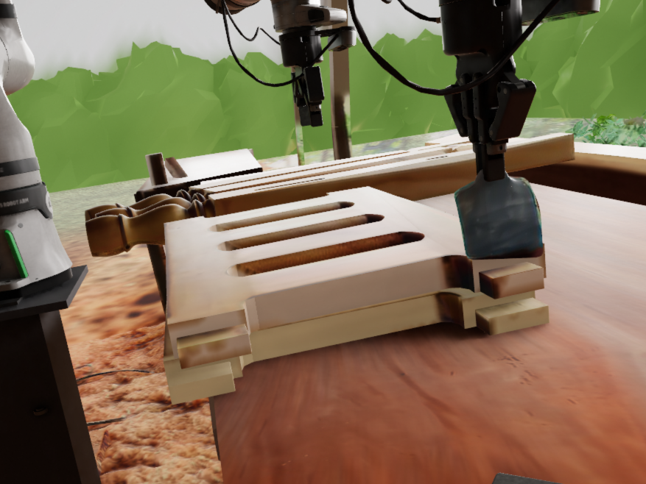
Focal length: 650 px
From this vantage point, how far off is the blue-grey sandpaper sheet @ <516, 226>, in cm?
66.7 centimetres
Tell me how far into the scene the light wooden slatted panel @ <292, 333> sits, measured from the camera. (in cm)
66.5 centimetres
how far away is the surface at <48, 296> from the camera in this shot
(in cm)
96.0 centimetres
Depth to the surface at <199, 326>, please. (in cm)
60.9 centimetres
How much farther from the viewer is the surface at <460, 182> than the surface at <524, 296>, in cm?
76.3 centimetres
